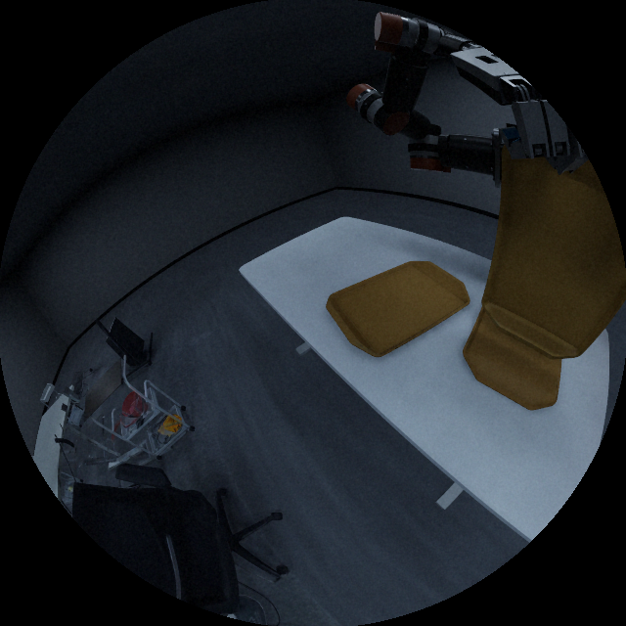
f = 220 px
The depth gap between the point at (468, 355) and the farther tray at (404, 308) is 7.7in.
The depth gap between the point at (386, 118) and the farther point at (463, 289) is 10.2in.
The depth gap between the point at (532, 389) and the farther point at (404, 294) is 14.8in.
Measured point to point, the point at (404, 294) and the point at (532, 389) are 19.4in apart.
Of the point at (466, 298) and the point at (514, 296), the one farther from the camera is the point at (466, 298).
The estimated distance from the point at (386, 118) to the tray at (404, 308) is 20.9in.
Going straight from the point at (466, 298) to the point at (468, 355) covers 9.0in.
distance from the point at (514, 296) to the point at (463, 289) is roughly 10.5in
